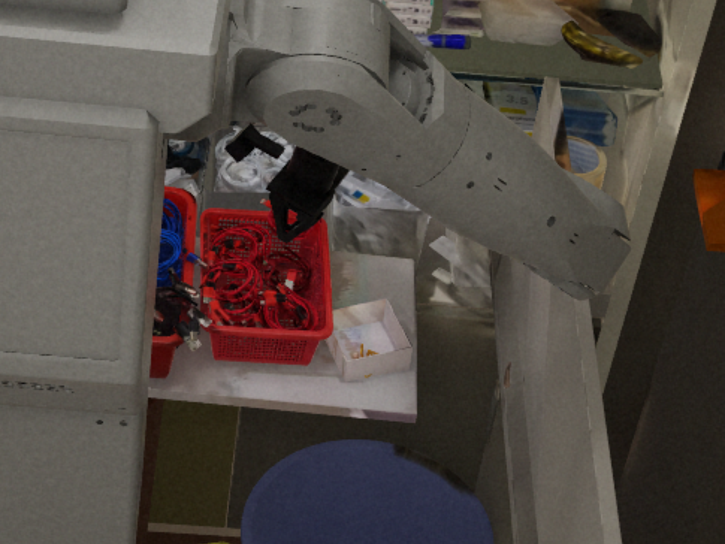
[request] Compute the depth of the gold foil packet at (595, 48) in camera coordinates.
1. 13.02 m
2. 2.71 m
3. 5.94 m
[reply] 2. 2.71 m
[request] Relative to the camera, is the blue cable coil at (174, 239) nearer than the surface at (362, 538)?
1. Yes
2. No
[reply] 1. Yes
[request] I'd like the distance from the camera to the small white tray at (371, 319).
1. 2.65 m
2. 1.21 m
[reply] 1. 2.65 m
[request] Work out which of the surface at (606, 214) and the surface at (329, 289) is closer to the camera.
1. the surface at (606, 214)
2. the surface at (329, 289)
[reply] 1. the surface at (606, 214)
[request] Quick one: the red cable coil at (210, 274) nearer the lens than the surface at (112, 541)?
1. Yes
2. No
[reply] 2. No
